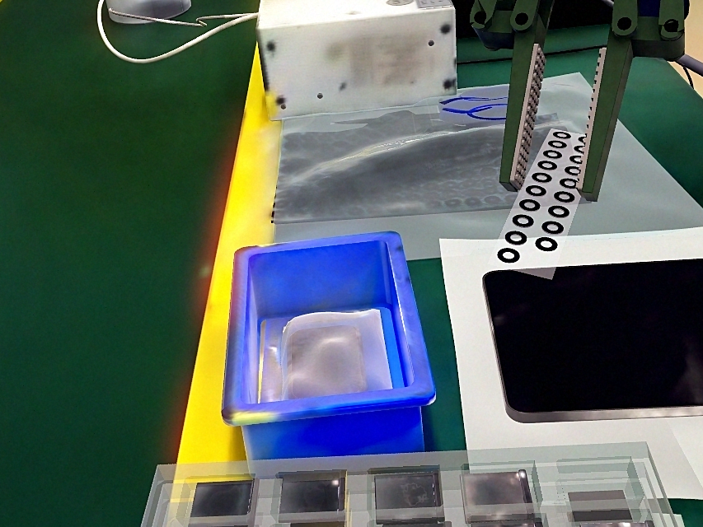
I'd like the distance from the camera to the blue bin @ x=285, y=296. No need to be exact.
~54cm
Depth of point x=646, y=145 from the viewer? No need to be exact.
~70cm
If you measured from the camera, would point x=26, y=13 or point x=312, y=420 be closer?
point x=312, y=420
quick check: point x=594, y=72 or point x=543, y=24 closer to cam?
point x=543, y=24
